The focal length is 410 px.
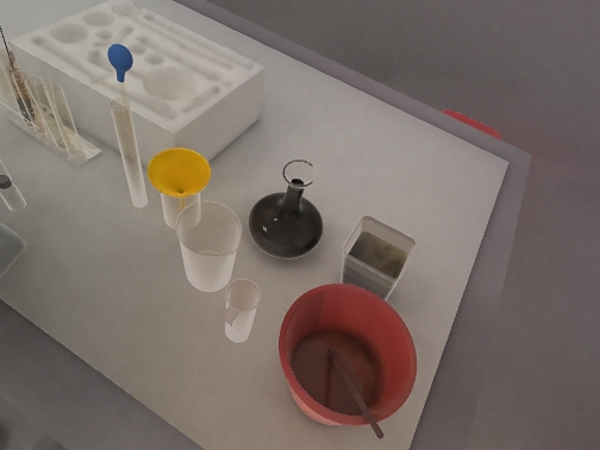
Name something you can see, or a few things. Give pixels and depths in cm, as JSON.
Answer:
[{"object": "blue rubber pipette bulb", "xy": [117, 54], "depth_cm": 57.7}, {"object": "clear acrylic test tube rack", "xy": [85, 145], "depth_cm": 86.0}, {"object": "large plastic beaker", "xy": [206, 222], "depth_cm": 73.9}, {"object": "yellow plastic funnel", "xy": [188, 181], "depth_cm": 78.4}, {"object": "clear plastic cup", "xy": [237, 331], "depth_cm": 66.3}, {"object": "dark round glass flask", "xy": [292, 236], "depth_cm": 77.6}]

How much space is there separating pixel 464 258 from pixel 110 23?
1.015 metres

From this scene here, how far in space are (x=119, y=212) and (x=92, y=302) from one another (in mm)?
203

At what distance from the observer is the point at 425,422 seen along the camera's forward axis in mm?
689

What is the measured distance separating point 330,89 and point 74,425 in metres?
1.027

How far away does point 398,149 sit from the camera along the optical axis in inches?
43.43

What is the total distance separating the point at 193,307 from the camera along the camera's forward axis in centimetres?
73.2

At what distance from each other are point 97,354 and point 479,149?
106.9 centimetres

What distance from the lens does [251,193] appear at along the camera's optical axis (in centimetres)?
91.9

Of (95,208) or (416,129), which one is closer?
(95,208)

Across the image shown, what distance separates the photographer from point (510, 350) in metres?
1.656

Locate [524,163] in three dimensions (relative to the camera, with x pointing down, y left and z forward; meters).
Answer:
(-0.174, -0.636, 1.168)

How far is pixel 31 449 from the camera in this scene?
92.7 centimetres

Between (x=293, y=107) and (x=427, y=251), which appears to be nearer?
(x=427, y=251)

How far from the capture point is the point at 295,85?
1200 mm

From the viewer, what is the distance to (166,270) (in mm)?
766

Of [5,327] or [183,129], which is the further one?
[183,129]

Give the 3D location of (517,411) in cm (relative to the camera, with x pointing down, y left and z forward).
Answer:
(68.4, -79.7, 151.0)
